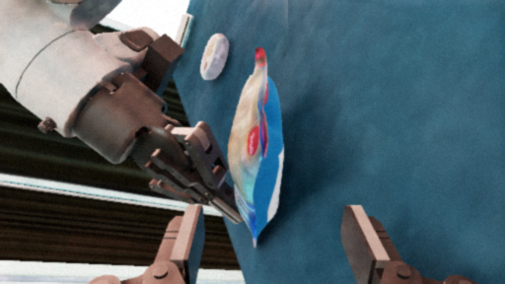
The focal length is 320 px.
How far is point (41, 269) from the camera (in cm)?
45.5
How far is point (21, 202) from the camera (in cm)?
76.9
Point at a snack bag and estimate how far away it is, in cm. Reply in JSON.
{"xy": [254, 197], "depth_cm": 23.2}
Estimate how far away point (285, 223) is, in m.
0.280
